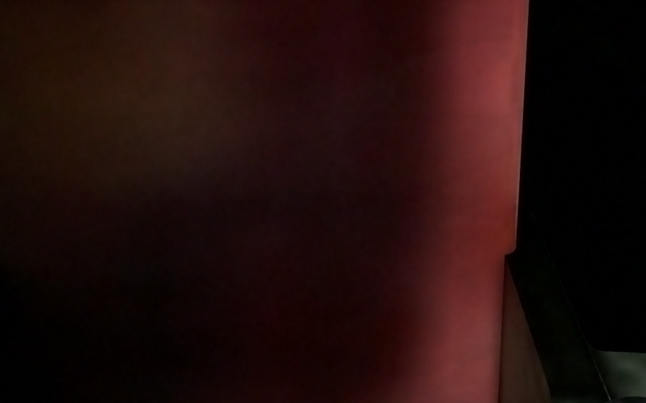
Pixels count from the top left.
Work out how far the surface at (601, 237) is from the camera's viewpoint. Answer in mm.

147 mm

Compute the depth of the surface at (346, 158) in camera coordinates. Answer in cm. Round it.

9 cm

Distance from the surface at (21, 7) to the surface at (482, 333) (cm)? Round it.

7 cm

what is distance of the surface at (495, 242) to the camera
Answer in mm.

91 mm

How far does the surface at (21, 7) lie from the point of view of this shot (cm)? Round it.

9 cm

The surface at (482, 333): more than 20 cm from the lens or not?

no

